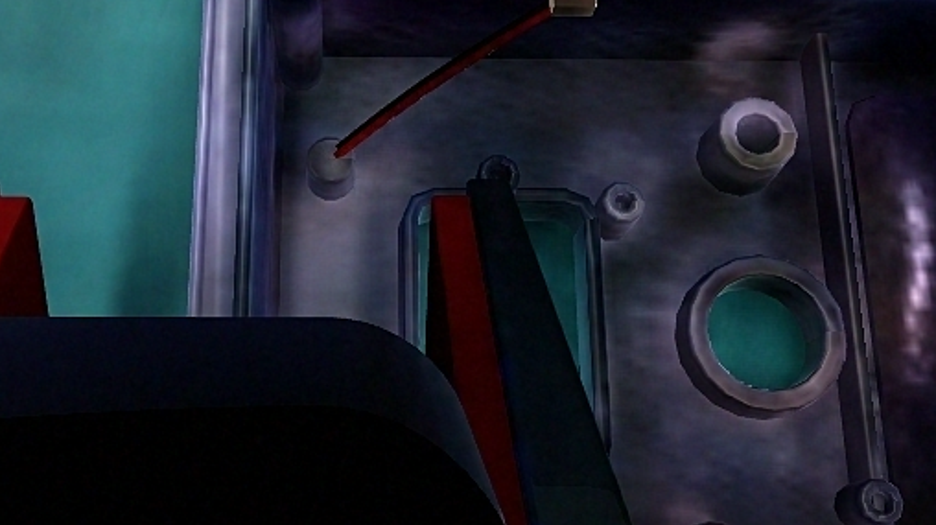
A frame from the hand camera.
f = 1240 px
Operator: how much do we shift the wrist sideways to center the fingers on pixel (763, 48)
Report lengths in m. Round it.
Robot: right 0.06 metres
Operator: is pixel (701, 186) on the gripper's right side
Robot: yes
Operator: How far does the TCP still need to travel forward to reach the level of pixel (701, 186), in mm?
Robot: ~48 millimetres
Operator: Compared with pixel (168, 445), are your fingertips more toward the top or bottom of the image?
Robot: top
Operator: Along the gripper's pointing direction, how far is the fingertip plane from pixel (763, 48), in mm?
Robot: ~61 millimetres
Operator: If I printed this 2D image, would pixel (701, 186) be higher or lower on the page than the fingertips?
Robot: higher
